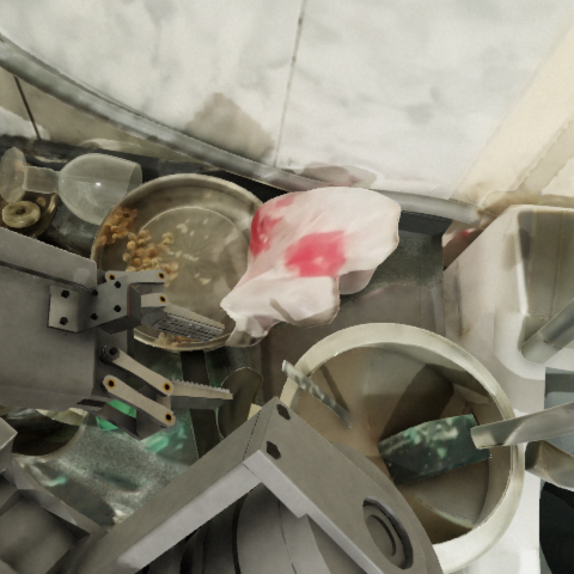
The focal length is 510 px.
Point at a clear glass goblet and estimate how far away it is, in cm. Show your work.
Location: (75, 182)
Endpoints: (0, 164), (124, 195)
Apparent size = √((124 - 0)² + (195 - 164)²) = 128 px
Physical size ≈ 16.2 cm
Distance from the camera = focal length · physical size / apparent size = 510 · 16.2 / 128 = 64.5 cm
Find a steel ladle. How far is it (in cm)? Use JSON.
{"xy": [310, 384], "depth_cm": 41.5}
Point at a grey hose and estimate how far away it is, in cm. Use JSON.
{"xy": [120, 121], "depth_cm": 60.1}
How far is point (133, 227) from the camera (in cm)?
60.7
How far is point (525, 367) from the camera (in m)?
0.548
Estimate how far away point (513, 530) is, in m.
0.503
